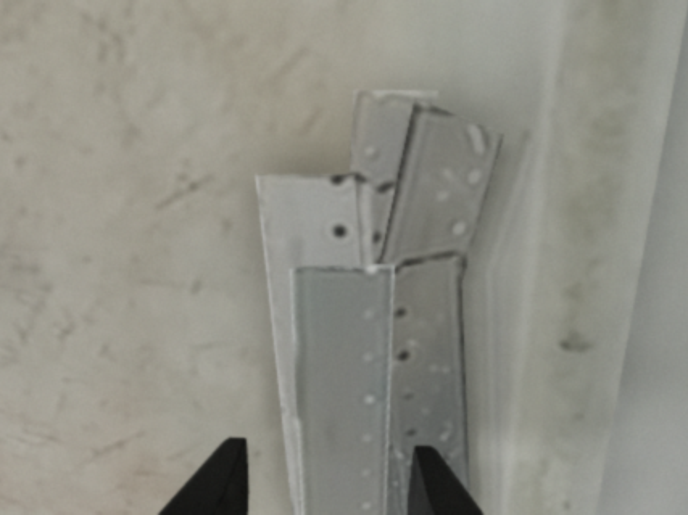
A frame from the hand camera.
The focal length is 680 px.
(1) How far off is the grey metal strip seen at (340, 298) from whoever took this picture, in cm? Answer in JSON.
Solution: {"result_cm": 9.8}
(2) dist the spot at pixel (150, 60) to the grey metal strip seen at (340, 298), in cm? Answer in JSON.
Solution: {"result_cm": 4.1}
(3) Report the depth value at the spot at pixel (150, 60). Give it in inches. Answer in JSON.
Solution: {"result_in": 3.5}
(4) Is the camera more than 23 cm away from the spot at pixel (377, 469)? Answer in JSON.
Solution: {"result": false}
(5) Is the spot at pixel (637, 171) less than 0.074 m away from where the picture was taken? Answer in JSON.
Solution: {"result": false}
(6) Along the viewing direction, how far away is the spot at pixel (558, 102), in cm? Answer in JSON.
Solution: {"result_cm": 9.0}
